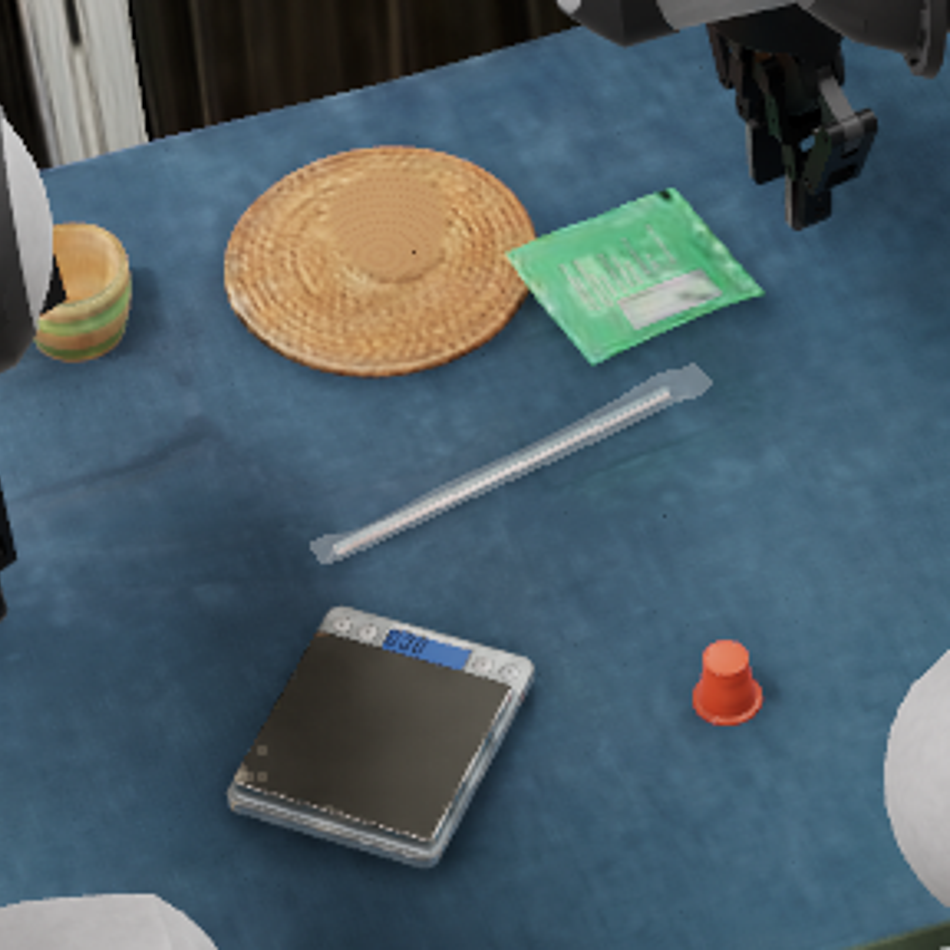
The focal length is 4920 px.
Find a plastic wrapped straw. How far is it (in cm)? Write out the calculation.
Pixel: (631, 410)
Edge pixels: (313, 552), (704, 372)
Span in the image = sqrt((704 - 313)**2 + (552 - 372)**2) = 430 px
Physical span ~ 21.5 cm
Depth = focal length * physical span / span in the image = 4920 * 21.5 / 430 = 246.0 cm
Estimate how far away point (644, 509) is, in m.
2.325
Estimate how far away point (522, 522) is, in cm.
232.8
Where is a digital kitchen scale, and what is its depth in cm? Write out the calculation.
Pixel: (400, 763)
Edge pixels: (287, 685), (478, 785)
Span in the image = sqrt((478 - 287)**2 + (785 - 685)**2) = 216 px
Physical span ~ 10.2 cm
Depth = focal length * physical span / span in the image = 4920 * 10.2 / 216 = 232.3 cm
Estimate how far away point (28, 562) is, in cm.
234.8
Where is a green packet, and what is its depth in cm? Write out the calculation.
Pixel: (648, 239)
Edge pixels: (544, 309), (718, 238)
Span in the image = sqrt((718 - 544)**2 + (309 - 238)**2) = 188 px
Physical span ~ 9.8 cm
Depth = focal length * physical span / span in the image = 4920 * 9.8 / 188 = 256.5 cm
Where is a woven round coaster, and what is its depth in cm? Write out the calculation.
Pixel: (410, 235)
Edge pixels: (224, 263), (513, 263)
Span in the image = 513 - 224 = 289 px
Physical span ~ 14.5 cm
Depth = focal length * physical span / span in the image = 4920 * 14.5 / 289 = 246.9 cm
